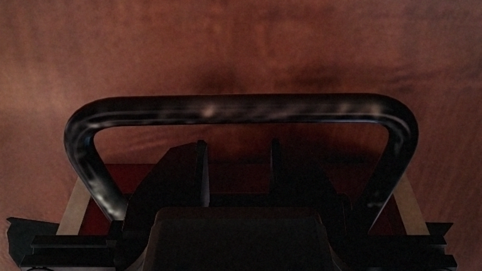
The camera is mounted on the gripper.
<question>What distance is the black drawer handle at (361, 188) from the robot's fingertips? (Unit: m)</question>
<answer>0.060 m</answer>
<question>Pixel (186, 133), relative to the gripper: left side or right side?</question>
<answer>left</answer>
<question>With a tolerance of 0.02 m, is the gripper pointed at pixel (127, 78)? Answer yes or no.</question>
<answer>no</answer>
<question>sideways move needed to align with pixel (246, 132)? (Unit: m)</question>
<answer>right: 0.003 m</answer>
<question>How much more forward travel do the fingers need to be level with pixel (246, 132)? (Unit: m)</question>
<answer>0.035 m</answer>
